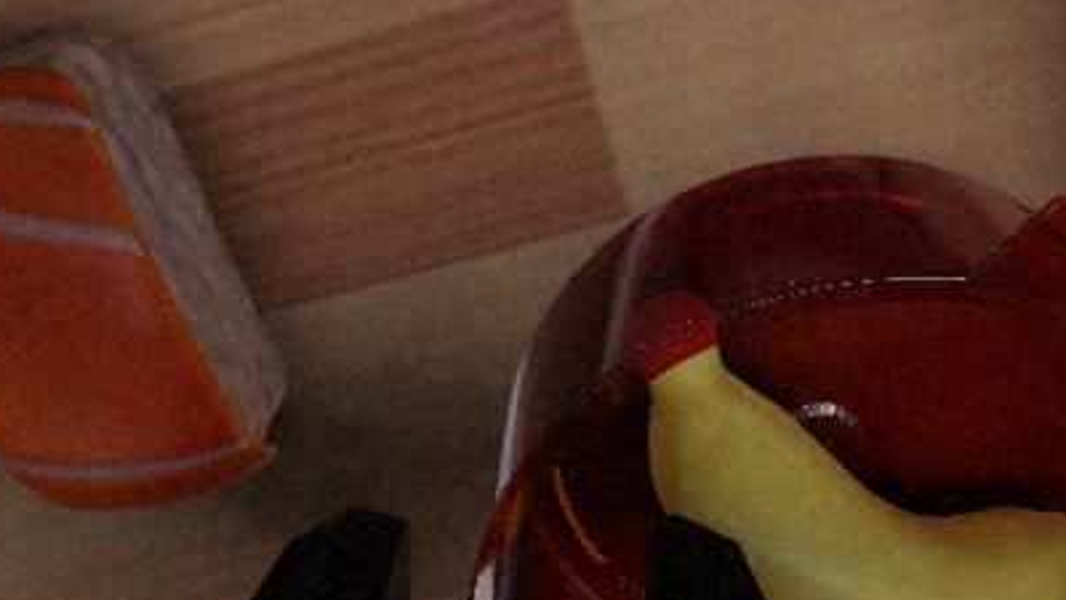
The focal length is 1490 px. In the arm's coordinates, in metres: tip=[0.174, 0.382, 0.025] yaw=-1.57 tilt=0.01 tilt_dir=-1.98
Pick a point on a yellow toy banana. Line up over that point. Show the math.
Yellow toy banana: pixel (1016, 598)
Where the gripper would land: (519, 456)
Gap right in the picture ≈ 0.060 m
Gap up in the picture ≈ -0.010 m
Picture right, in the arm's axes = (cos(yaw), sin(yaw)) = (cos(-1.57), sin(-1.57)) = (0.001, -1.000)
Picture up, in the arm's axes = (-sin(yaw), cos(yaw)) = (1.000, 0.001)
Move = gap right × picture right + gap up × picture up = 0.060 × (0.001, -1.000) + (-0.010) × (1.000, 0.001) = (-0.010, -0.060) m
Target = tip + move = (0.174, 0.382) + (-0.010, -0.060) = (0.164, 0.322) m
Length of the move = √((-0.010)² + (-0.060)²) = 0.061 m
Lined up before moving (within 0.02 m)? 0.061 ≥ 0.02, so no
